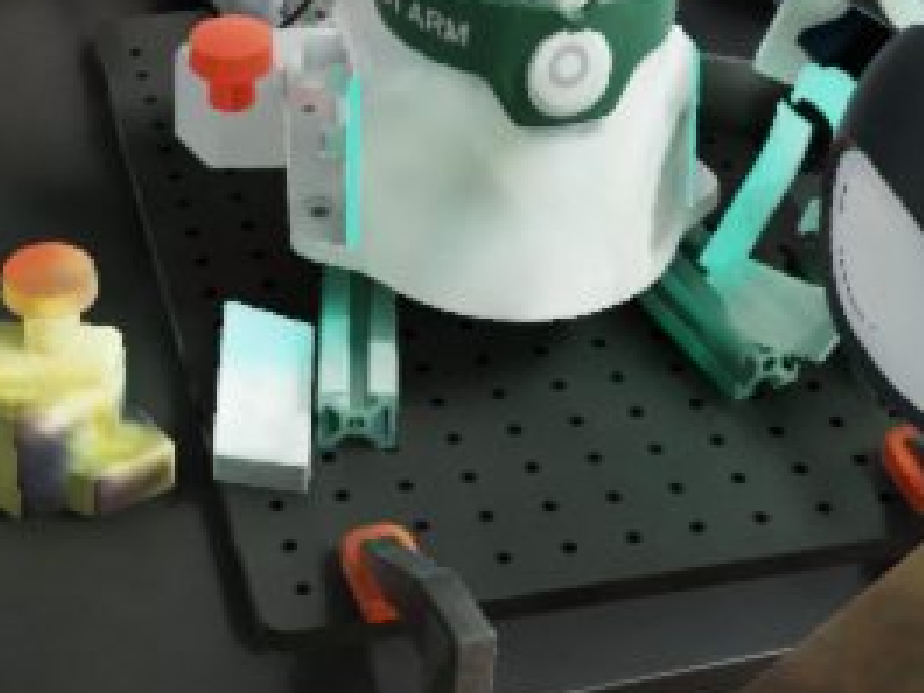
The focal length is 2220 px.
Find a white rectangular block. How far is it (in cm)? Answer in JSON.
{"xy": [267, 344], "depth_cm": 93.4}
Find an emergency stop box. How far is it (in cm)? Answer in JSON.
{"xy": [47, 435], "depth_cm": 86.3}
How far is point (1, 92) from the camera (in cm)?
115.1
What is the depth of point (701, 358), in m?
0.945
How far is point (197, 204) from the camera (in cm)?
104.5
